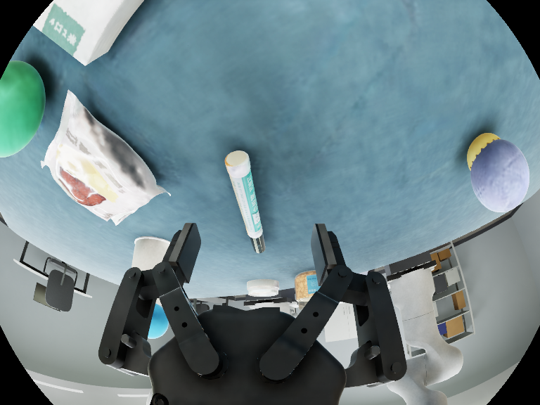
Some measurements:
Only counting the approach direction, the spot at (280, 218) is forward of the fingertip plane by 5 centimetres.
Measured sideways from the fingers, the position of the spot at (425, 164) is 15 centimetres to the right.
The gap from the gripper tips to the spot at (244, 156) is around 5 centimetres.
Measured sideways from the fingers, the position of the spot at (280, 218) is 2 centimetres to the right.
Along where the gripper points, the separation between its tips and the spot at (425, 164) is 3 centimetres.
